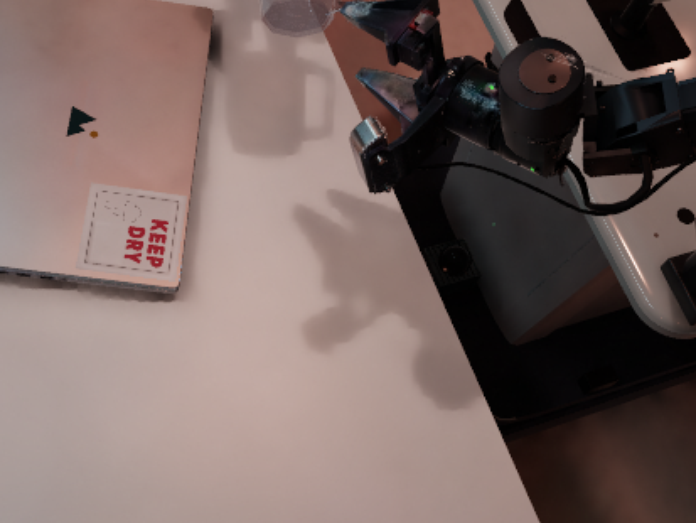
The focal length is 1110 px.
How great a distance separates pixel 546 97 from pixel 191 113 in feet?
1.376

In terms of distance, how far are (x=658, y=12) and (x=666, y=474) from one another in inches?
34.26

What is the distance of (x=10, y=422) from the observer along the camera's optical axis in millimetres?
948

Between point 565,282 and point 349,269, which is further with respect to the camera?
point 565,282

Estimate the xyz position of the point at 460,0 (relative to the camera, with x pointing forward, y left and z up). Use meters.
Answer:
(2.225, -0.224, 0.517)

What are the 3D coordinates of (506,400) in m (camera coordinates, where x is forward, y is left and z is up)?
(1.715, -0.240, -0.211)

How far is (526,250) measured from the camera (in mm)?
1614

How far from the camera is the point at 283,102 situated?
1.143 meters

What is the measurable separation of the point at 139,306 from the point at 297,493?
22.3 cm

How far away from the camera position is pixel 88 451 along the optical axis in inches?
37.41

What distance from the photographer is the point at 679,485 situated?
73.16 inches

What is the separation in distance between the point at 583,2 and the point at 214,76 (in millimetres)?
439

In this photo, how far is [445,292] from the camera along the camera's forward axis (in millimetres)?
1763

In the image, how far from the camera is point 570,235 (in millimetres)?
1489

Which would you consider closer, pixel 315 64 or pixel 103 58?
pixel 103 58

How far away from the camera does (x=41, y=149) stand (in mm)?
1042

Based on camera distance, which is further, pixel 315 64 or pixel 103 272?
pixel 315 64

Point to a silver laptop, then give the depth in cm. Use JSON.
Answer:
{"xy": [112, 194], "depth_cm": 103.5}
